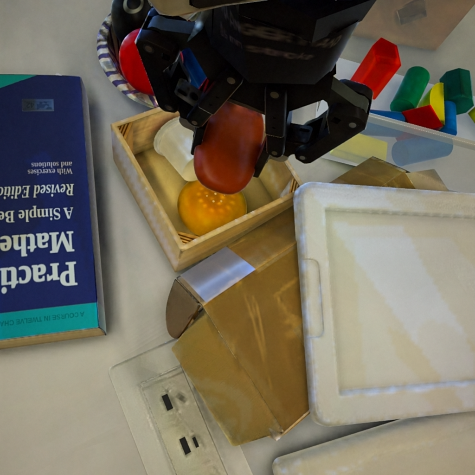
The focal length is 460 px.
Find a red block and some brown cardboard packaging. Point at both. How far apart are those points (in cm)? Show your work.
Red block: at (386, 58), depth ~ 49.9 cm
Brown cardboard packaging: at (234, 348), depth ~ 35.9 cm
Gap in the image plane ~ 32.8 cm
Depth gap = 49.9 - 35.9 = 14.0 cm
Distance = sqrt(gap in the image plane**2 + depth gap**2) = sqrt(32.8**2 + 14.0**2) = 35.7 cm
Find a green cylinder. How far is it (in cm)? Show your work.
Location: (407, 102)
Edges: (399, 85), (421, 96)
Size in pixels = sqrt((421 - 399)**2 + (96 - 85)**2) = 25 px
Actual size ~ 2.9 cm
Depth = focal length * actual size / size in pixels = 460 * 2.9 / 25 = 53.4 cm
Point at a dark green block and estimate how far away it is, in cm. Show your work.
Location: (458, 80)
Edges: (453, 69), (463, 113)
Size in pixels = sqrt((463 - 453)**2 + (113 - 69)**2) = 45 px
Actual size ~ 5.4 cm
Depth = focal length * actual size / size in pixels = 460 * 5.4 / 45 = 55.2 cm
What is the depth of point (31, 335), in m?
0.341
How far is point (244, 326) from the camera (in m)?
0.366
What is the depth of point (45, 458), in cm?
35.5
